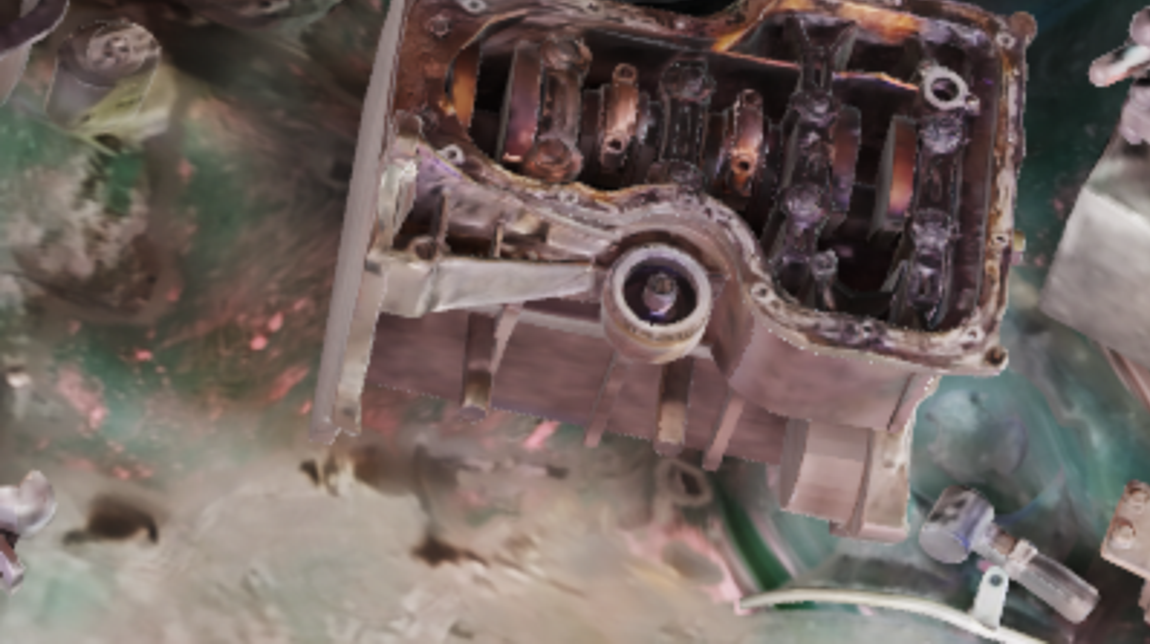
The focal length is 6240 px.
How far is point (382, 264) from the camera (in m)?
4.093
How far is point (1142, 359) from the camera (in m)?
4.544
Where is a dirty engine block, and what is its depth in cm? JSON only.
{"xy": [472, 267], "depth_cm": 412.0}
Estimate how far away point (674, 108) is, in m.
4.216
